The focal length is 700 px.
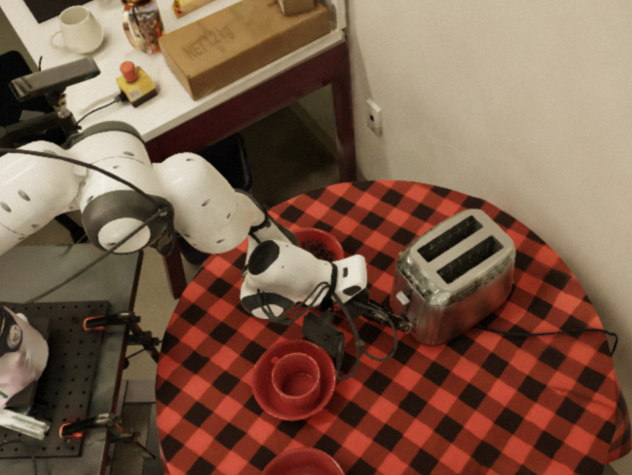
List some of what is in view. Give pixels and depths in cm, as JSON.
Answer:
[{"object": "silver toaster", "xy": [466, 278], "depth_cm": 127.8}, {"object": "long cardboard box", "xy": [217, 36], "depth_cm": 187.7}, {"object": "emergency stop button", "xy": [132, 77], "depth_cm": 182.0}, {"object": "cream container", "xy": [79, 34], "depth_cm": 194.5}, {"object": "red mug", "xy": [301, 391], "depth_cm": 137.7}]

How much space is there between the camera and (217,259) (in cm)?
157.4

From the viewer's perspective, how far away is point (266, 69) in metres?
1.904

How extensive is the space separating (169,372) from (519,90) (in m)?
0.927

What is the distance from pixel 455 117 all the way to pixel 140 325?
1.267 meters

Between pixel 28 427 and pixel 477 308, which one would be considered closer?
pixel 28 427

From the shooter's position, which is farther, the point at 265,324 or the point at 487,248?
the point at 265,324

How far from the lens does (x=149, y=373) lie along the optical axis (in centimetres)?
225.4

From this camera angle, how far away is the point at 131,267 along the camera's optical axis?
57.13 inches

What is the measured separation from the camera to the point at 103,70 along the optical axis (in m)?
1.957

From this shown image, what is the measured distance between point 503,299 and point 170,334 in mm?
700

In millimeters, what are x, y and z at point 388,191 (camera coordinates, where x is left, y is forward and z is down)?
(-170, 1637, -108)

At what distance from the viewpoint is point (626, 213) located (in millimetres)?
1345

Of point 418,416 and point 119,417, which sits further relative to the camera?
point 418,416

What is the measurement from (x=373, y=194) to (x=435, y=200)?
14.6 centimetres

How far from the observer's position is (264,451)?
132.8cm

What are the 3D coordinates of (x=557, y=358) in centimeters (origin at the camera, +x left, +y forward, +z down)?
(-48.0, 137.5, 24.0)

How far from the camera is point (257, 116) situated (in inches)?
79.73
